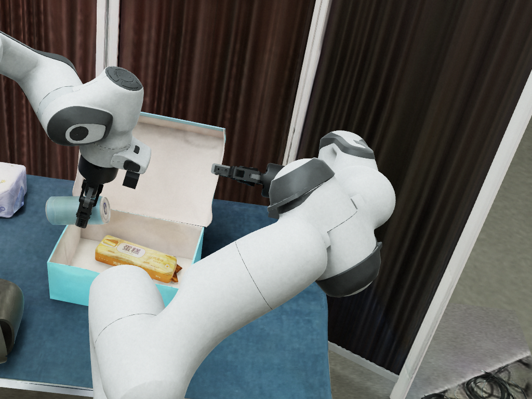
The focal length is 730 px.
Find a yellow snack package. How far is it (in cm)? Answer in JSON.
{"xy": [165, 269], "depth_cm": 158.3}
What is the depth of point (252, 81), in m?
1.916
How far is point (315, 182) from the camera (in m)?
1.052
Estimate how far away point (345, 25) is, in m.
1.814
